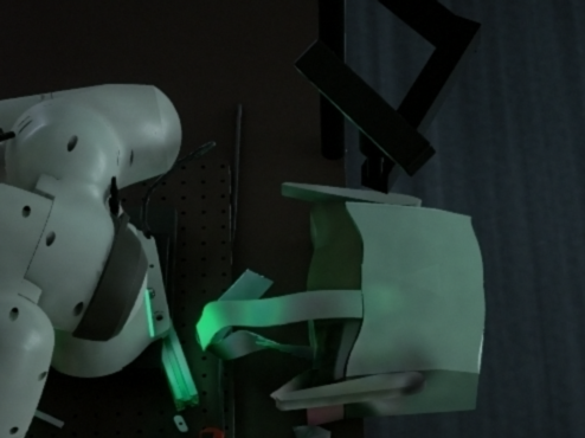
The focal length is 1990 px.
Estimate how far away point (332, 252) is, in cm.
239.0
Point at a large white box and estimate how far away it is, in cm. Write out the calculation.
Position in the image: (406, 270)
Opposite edges: (222, 295), (484, 323)
Size in the image = sqrt((484 - 222)^2 + (323 - 295)^2) = 263 px
Real size: about 31.7 cm
Distance from the camera = focal length * real size / size in the image = 1990 * 31.7 / 263 = 239.9 cm
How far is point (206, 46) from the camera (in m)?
2.734
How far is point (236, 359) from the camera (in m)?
2.413
